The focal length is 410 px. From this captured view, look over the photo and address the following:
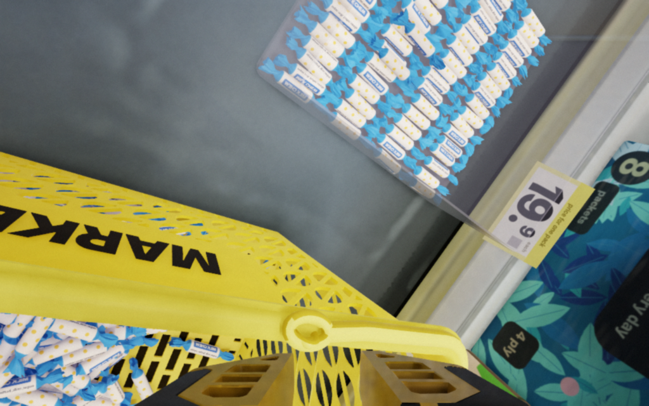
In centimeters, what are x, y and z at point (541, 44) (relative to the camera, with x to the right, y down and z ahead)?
(25.8, -18.9, 48.3)

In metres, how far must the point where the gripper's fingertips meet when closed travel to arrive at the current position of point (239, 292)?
0.097

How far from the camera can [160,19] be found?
0.316 metres

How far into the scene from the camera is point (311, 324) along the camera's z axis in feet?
0.641

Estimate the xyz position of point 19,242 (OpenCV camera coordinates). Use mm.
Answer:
(-138, 18, 184)

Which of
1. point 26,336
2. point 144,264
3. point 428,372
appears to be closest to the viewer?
point 428,372

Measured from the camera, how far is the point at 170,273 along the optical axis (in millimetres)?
215

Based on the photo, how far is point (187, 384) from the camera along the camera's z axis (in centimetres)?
9.8

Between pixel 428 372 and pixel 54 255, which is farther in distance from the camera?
pixel 54 255

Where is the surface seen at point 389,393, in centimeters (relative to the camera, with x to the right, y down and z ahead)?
(1.5, 4.4, 9.3)

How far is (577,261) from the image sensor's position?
407mm

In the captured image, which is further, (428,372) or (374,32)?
(374,32)

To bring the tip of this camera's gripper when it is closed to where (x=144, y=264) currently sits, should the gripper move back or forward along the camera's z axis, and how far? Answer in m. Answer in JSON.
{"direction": "forward", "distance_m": 0.071}

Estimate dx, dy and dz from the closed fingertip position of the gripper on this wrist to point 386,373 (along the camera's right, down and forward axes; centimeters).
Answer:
(1.5, -1.4, -3.6)

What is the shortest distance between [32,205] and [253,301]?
14.7cm

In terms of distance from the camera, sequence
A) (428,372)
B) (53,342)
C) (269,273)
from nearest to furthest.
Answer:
(428,372)
(269,273)
(53,342)

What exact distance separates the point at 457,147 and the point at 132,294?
40.5 centimetres

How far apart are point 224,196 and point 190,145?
0.191 feet

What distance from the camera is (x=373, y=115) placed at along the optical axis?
0.409 metres

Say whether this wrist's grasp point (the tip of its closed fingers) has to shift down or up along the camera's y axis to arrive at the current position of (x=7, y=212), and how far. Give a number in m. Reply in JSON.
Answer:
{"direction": "up", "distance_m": 0.054}

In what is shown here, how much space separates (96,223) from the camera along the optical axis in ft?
0.794

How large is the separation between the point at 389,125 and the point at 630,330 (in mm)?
284

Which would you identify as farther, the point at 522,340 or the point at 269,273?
the point at 522,340

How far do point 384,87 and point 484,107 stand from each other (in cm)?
14.1

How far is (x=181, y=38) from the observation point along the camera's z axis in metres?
0.327

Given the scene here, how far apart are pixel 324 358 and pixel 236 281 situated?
0.158 m

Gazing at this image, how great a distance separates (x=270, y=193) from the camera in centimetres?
41.0
